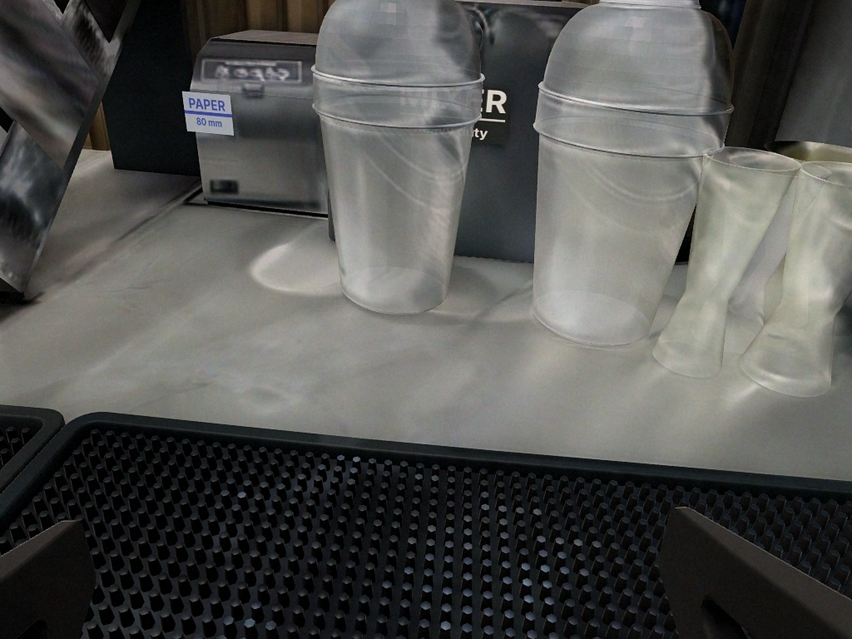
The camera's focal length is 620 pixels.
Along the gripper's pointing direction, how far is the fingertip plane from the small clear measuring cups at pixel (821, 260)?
0.18 m
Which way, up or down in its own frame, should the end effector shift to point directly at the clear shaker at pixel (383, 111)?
up
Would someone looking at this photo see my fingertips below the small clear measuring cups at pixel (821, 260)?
yes
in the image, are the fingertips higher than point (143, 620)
yes
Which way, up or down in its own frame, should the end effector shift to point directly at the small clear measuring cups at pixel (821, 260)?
down
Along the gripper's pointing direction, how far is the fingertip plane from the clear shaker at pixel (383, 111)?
0.23 m
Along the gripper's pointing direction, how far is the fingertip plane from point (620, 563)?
0.07 m
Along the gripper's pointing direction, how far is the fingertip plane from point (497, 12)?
0.35 m
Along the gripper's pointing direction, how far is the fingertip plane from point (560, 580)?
0.06 m
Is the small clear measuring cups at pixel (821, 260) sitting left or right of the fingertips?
right
